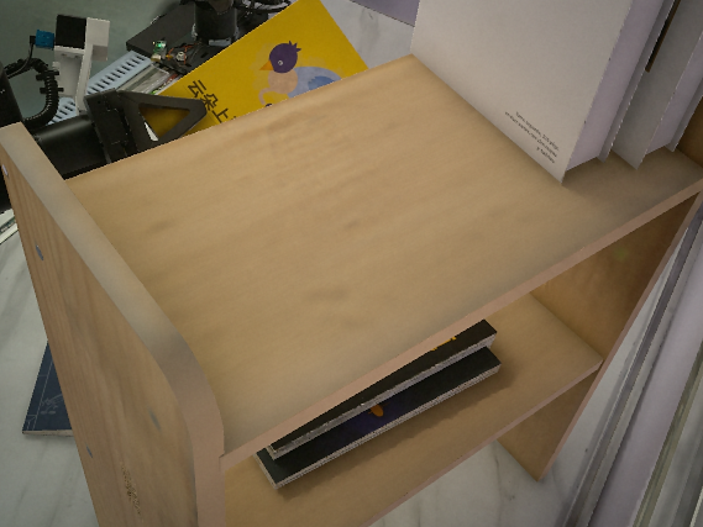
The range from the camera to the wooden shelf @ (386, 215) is 49.3 centimeters.
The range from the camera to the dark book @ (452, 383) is 66.2 centimeters.
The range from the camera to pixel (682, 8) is 47.3 centimeters.
